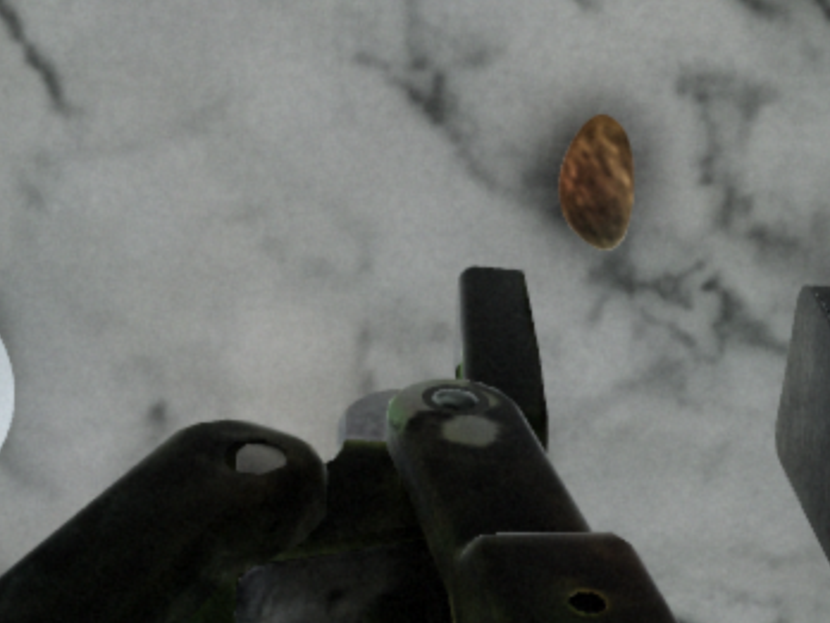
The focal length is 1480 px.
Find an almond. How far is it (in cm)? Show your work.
Position in the image: (587, 216)
Opposite edges: (596, 114), (596, 247)
Apparent span = 247 - 114 = 133 px
Physical span ≈ 2.0 cm
Depth = focal length * physical span / apparent span = 1480 * 2.0 / 133 = 22.3 cm
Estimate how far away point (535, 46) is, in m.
0.224
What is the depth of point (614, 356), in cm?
24.1
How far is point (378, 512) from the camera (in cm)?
12.2
